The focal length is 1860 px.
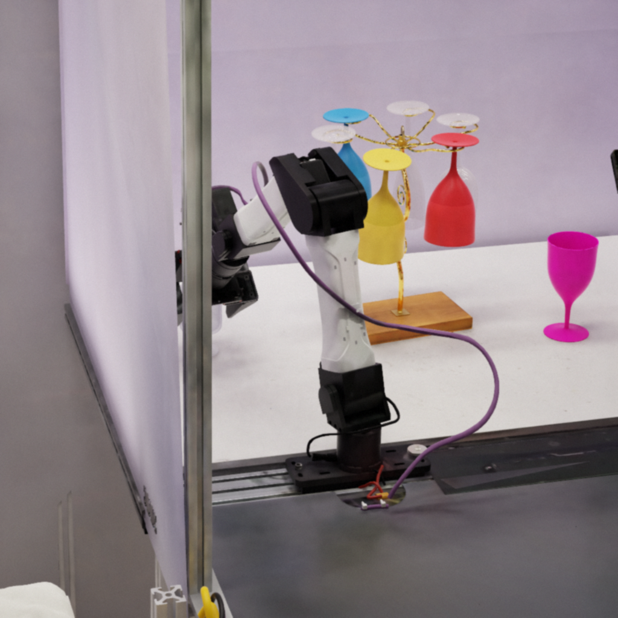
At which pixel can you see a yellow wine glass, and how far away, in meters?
(380, 236), 2.916 meters

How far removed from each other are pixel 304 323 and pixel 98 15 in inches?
28.28

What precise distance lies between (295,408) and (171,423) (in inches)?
20.73

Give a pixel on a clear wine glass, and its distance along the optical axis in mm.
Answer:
(460, 117), 3039 mm

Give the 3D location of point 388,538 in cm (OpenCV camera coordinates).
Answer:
(10.7, 30.7, 248.4)

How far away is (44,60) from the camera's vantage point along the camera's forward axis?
3.109 m

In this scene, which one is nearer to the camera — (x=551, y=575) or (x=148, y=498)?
(x=551, y=575)

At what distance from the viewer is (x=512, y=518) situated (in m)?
2.538

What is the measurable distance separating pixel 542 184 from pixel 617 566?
1162 mm

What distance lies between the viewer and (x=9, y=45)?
10.114 ft

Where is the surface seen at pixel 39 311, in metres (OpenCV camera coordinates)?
(-0.476, 0.004, 3.286)

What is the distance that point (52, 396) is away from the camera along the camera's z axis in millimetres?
3359

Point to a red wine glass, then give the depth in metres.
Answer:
(449, 209), 2.942 metres

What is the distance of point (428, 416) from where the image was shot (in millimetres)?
2818

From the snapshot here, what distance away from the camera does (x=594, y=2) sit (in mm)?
3319

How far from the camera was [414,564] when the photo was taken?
242.4 centimetres

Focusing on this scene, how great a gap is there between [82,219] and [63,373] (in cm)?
41.7

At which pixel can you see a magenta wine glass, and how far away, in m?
(571, 257), 3.004 m

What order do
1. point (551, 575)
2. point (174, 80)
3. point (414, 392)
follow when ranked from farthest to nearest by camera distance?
point (174, 80) > point (414, 392) > point (551, 575)

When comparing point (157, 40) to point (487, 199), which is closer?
point (157, 40)

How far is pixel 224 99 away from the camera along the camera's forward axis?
3.210 m
